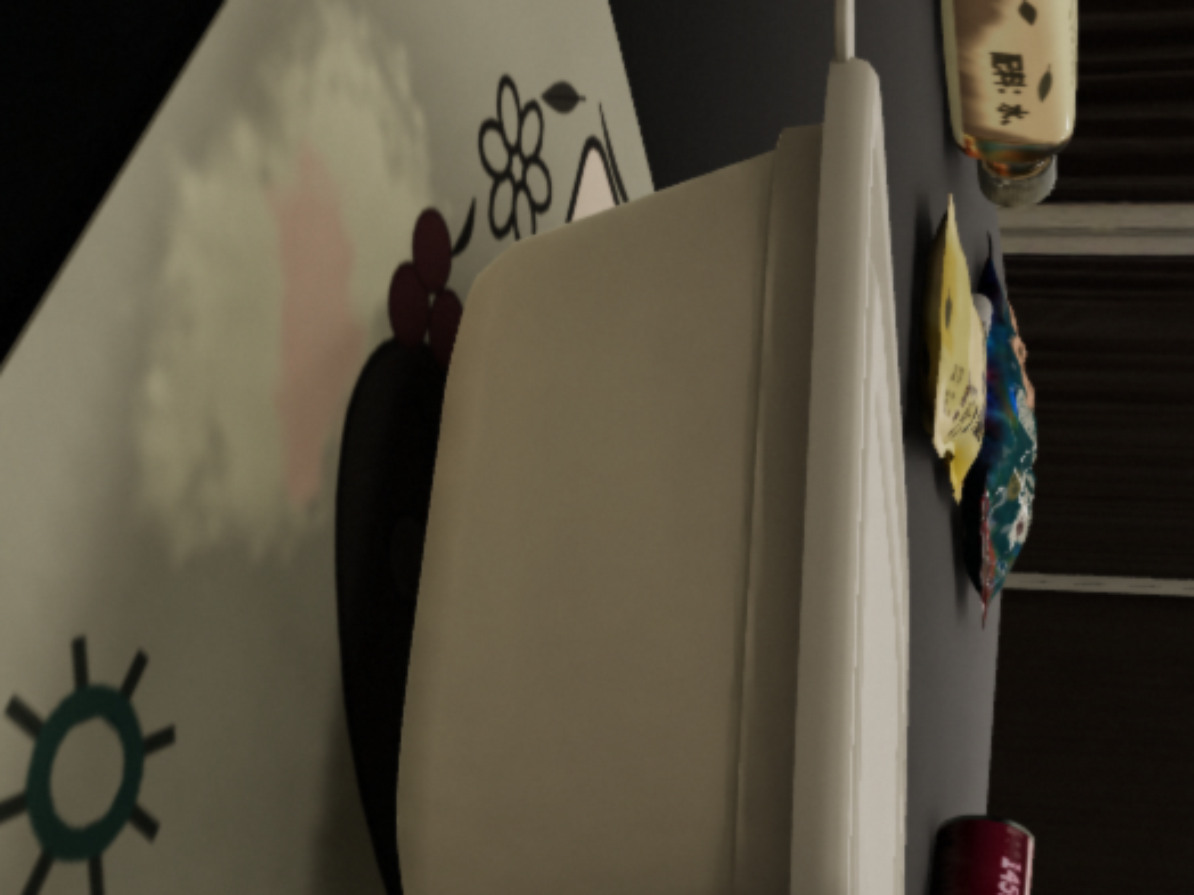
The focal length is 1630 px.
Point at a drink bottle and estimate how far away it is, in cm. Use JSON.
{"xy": [1015, 80], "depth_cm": 74.9}
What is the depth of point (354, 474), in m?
0.195
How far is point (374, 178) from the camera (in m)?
0.196
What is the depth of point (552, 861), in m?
0.163
